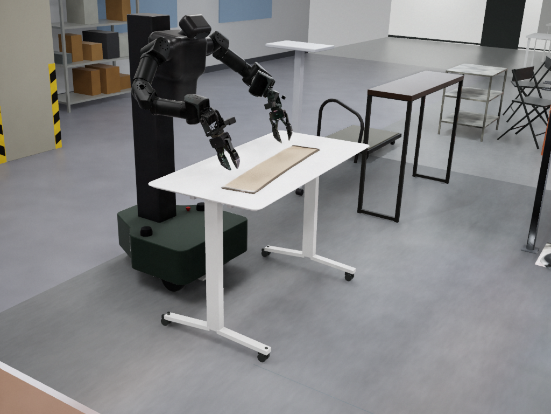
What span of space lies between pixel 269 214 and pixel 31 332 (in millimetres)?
2023

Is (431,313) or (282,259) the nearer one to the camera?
(431,313)

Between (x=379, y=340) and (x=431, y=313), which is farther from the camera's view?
(x=431, y=313)

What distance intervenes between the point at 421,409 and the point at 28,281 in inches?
88.31

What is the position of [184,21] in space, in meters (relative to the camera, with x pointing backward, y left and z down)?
(-3.174, 0.444, -0.906)

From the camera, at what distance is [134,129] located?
359.3 centimetres

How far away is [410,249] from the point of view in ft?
13.876

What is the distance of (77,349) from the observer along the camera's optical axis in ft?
9.967

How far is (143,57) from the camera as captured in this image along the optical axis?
3072mm

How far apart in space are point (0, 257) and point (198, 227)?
4.156ft

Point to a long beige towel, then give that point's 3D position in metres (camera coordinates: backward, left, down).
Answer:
(271, 172), at (-3.072, 0.019, -0.162)

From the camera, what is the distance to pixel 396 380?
290.1 cm

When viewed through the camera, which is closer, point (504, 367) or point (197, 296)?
point (504, 367)

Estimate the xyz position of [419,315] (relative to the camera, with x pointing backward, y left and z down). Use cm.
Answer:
(-344.8, -76.9, 57.4)

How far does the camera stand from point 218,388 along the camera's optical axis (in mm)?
2800

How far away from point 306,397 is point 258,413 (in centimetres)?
23.4

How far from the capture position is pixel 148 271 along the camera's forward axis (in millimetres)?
3519

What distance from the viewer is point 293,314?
3410 mm
